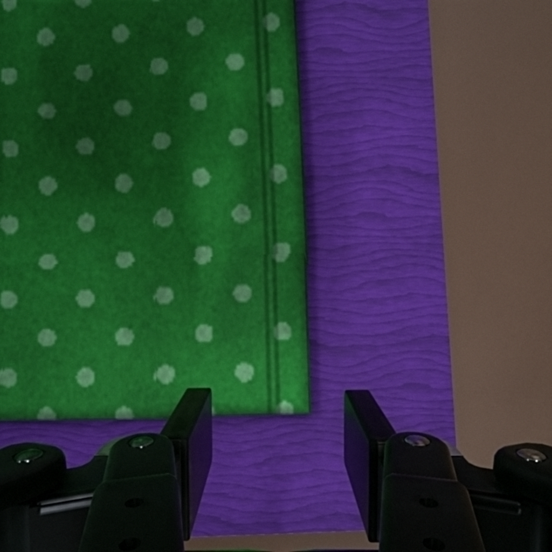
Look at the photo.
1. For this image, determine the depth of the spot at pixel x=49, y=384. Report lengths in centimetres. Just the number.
22.3
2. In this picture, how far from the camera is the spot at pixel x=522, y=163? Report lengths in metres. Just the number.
0.317
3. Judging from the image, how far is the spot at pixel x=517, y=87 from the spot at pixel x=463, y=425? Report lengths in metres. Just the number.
0.223
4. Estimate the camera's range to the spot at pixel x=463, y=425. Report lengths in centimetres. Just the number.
31.0
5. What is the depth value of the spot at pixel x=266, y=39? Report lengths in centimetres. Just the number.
22.9
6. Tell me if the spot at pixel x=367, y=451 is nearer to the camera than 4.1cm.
nope
